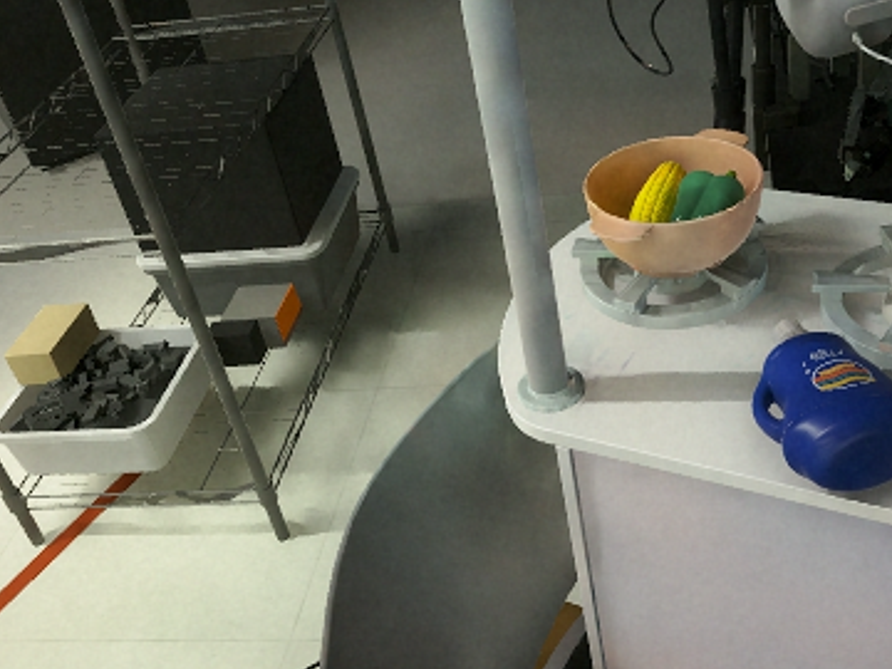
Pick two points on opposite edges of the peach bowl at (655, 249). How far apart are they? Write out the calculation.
Real span: about 11.1 cm
Edge pixels: (592, 221), (763, 191)
Span in pixels = sqrt((763 - 592)^2 + (221 - 191)^2) = 174 px
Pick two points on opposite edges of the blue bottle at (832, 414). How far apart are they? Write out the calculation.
Real span: about 7.5 cm
Edge pixels: (785, 462), (879, 369)
Span in pixels = sqrt((879 - 785)^2 + (462 - 369)^2) = 132 px
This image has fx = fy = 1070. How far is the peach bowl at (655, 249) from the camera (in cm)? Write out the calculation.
Distance from the camera = focal length * real span / span in pixels = 1070 * 11.1 / 174 = 68.3 cm
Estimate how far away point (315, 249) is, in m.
2.097
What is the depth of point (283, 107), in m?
2.043
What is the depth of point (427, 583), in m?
0.769
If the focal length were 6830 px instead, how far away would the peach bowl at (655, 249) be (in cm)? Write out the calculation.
Distance from the camera = focal length * real span / span in pixels = 6830 * 11.1 / 174 = 435.7 cm
